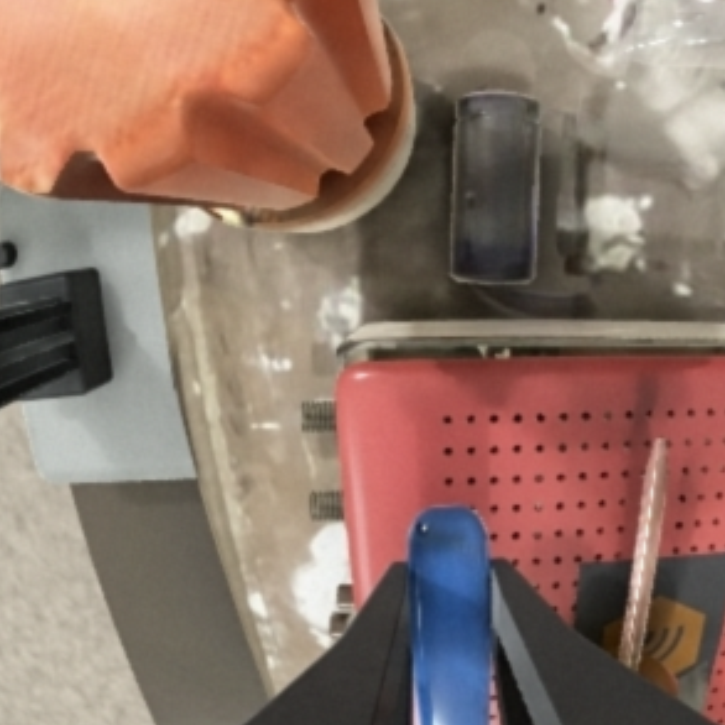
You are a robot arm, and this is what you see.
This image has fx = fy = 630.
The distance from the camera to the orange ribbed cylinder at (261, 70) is 0.054 metres.
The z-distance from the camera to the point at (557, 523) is 0.139 metres.
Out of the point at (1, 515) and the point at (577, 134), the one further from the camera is the point at (1, 515).
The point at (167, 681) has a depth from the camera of 1.169 metres.
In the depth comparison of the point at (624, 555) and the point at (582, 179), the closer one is the point at (624, 555).
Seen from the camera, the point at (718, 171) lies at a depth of 0.162 metres.
